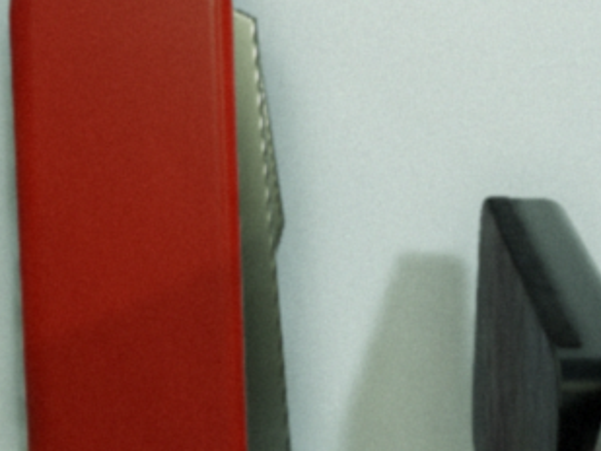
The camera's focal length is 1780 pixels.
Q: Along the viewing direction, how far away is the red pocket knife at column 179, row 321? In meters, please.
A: ~0.150 meters.
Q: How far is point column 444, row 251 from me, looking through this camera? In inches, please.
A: ~6.6 inches.
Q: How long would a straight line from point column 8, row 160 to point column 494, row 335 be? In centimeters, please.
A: ~5.4 centimeters.
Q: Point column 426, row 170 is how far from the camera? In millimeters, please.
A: ~166 millimeters.
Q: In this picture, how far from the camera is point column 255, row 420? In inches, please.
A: ~6.1 inches.
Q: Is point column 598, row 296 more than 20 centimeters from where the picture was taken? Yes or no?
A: No.
